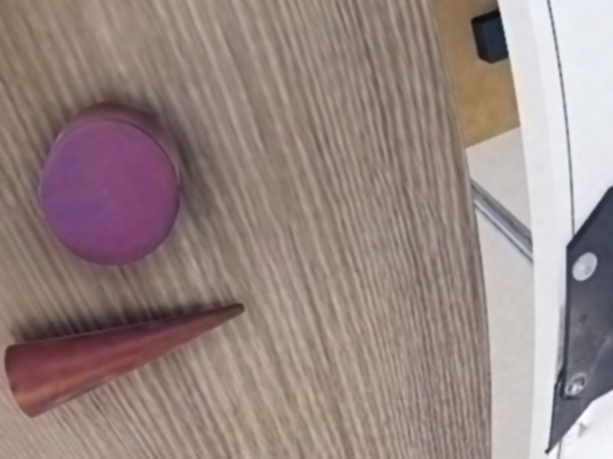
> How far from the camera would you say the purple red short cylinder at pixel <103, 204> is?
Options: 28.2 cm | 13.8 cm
13.8 cm
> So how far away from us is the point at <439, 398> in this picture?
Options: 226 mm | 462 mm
226 mm
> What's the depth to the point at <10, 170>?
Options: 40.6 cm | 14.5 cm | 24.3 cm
14.5 cm
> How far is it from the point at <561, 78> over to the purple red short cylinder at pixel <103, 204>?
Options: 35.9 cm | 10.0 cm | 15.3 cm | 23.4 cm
15.3 cm
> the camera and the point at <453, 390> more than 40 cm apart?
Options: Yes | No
No
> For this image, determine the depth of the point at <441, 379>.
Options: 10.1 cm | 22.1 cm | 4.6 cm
22.1 cm
